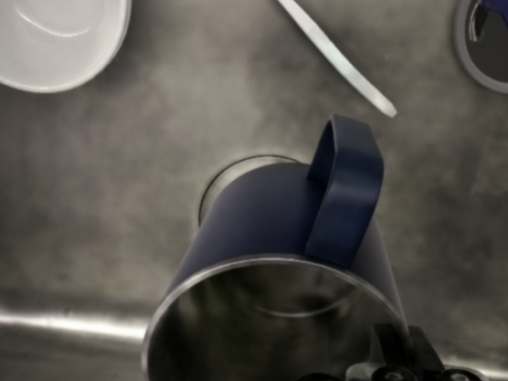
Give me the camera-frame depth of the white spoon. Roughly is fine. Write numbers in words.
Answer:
thirty-two centimetres
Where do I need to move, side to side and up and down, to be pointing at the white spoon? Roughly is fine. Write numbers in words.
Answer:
one centimetre to the left / thirteen centimetres up
